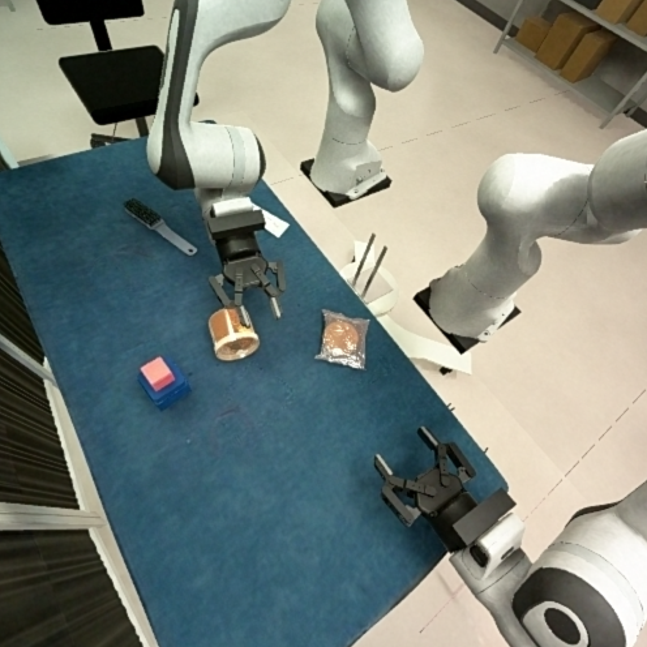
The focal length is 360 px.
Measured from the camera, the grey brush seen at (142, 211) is 82.6 cm away.
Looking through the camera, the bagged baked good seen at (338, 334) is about 75.1 cm away.
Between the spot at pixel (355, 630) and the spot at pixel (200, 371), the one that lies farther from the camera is the spot at pixel (200, 371).
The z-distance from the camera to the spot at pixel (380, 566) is 58.8 cm.
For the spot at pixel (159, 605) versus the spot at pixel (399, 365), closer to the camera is the spot at pixel (159, 605).
